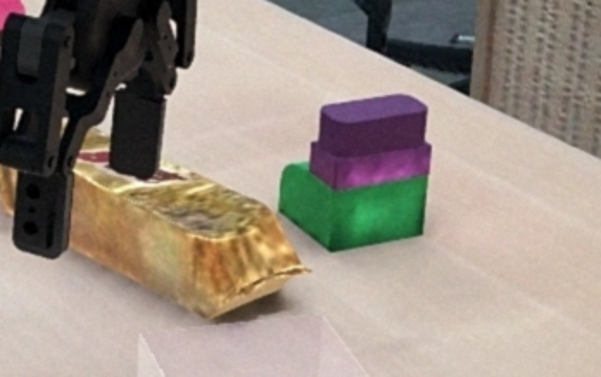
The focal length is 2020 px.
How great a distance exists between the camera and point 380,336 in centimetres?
104.7

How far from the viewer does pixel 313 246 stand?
1142 millimetres

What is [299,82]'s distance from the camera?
138.1cm

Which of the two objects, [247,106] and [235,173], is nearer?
[235,173]

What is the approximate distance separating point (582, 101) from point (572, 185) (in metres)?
0.99

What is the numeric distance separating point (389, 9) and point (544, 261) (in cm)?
111.5

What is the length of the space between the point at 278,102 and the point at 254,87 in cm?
3.1

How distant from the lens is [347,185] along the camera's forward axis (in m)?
1.12

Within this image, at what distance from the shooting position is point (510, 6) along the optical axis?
2328 millimetres

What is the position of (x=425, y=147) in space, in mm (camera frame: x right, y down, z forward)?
(70, -23, 1139)

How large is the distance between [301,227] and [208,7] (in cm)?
39.4

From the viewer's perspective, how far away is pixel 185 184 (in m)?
1.10

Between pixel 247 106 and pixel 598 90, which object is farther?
pixel 598 90

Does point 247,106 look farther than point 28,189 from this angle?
Yes

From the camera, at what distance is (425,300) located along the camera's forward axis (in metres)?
1.09

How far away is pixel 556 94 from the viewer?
2.26m

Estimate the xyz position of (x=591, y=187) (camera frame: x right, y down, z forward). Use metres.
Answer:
(0.178, -0.001, 1.243)
